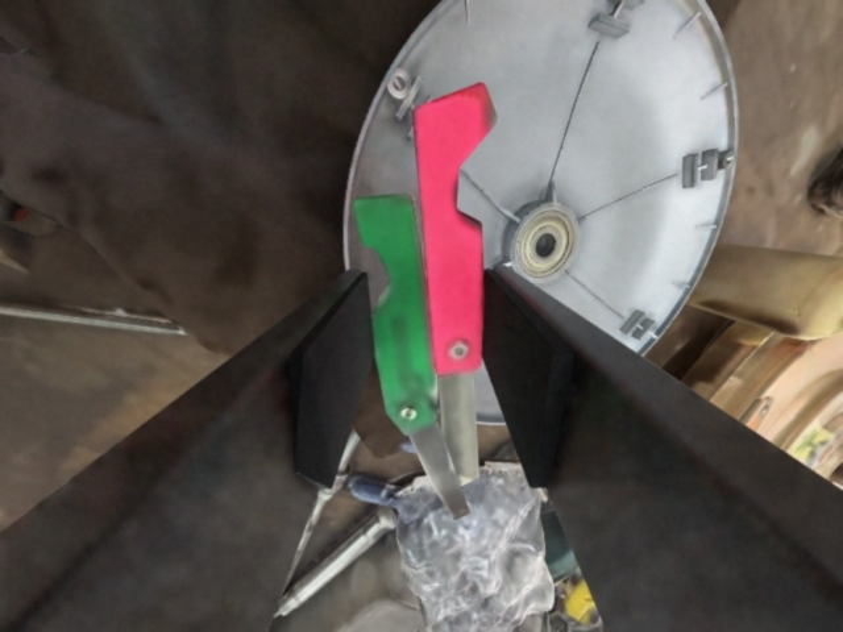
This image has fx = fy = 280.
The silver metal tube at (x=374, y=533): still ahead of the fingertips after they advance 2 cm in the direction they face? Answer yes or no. yes
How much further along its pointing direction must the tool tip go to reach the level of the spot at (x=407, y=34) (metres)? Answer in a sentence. Looking down the gripper's axis, the fingertips are behind the spot at (x=407, y=34) by 0.059 m.
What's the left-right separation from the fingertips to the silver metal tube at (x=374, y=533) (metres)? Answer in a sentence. The horizontal offset in the image from the tool tip to the silver metal tube at (x=374, y=533) is 0.036 m left.
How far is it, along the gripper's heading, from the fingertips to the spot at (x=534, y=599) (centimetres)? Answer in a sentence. Projected onto the approach axis, the distance from the fingertips to the spot at (x=534, y=599) comes to 3.0 cm.
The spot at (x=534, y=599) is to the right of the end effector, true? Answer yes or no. yes
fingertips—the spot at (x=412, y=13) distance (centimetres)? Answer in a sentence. The Euclidean distance from the gripper fingertips to the spot at (x=412, y=13) is 11.9 cm.
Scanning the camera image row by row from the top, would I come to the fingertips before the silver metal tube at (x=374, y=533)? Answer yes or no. Yes.
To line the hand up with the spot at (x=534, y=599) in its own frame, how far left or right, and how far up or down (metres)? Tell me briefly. You'd move 0.082 m right and 0.241 m down.
